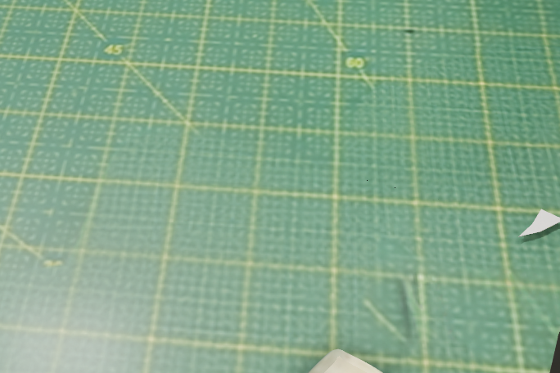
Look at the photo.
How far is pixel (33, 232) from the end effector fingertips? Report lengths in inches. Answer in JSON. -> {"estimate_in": 5.2}
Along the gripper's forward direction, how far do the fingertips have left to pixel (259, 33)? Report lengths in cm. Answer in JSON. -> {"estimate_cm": 17.9}
